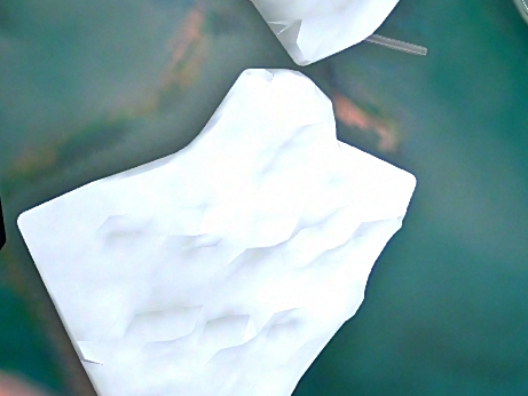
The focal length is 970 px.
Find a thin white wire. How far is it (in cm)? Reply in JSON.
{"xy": [394, 44], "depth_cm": 24.2}
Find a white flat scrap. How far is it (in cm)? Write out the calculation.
Position in the image: (175, 354)
Edges: (95, 391), (415, 185)
Apparent size = sqrt((415 - 95)^2 + (391 - 185)^2) = 381 px
Physical size ≈ 9.4 cm
Distance = focal length * physical size / apparent size = 970 * 9.4 / 381 = 23.9 cm
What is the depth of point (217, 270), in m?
0.228
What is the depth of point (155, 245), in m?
0.221
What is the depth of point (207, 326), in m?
0.237
